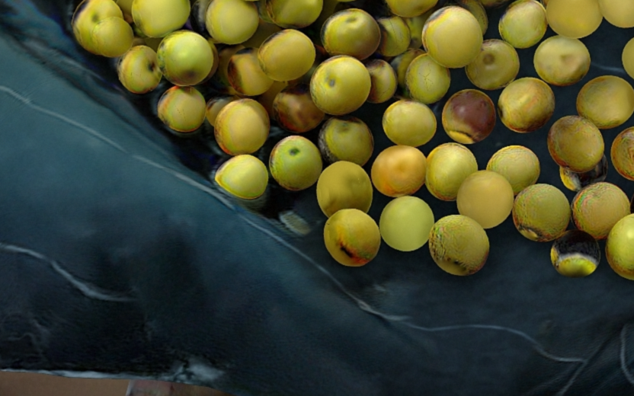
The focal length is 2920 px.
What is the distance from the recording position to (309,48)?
5.519 ft

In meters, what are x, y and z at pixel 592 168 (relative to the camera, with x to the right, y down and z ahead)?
(0.158, -0.017, 1.678)

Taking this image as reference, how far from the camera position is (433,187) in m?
1.68

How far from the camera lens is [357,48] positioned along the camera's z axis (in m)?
1.69

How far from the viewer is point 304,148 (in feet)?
5.50

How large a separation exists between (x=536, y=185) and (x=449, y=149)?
0.181 feet

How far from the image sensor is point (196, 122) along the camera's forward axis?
67.04 inches

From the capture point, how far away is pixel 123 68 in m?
1.70

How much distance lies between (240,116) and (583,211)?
204 mm

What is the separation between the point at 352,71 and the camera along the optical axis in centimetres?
167.2

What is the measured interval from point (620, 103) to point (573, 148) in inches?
1.57

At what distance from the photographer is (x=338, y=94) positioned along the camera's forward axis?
65.69 inches

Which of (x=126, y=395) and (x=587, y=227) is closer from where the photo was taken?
(x=587, y=227)

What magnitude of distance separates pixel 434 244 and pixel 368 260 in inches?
1.53

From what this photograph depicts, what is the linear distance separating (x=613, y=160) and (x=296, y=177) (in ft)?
0.59

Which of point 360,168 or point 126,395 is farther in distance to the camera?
point 126,395

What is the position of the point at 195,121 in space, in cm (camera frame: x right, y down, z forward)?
(-7.1, -4.5, 170.2)

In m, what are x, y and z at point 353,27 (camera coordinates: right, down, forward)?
(0.021, -0.098, 1.684)

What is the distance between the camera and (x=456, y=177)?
1.67m

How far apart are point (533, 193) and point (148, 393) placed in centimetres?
28.2
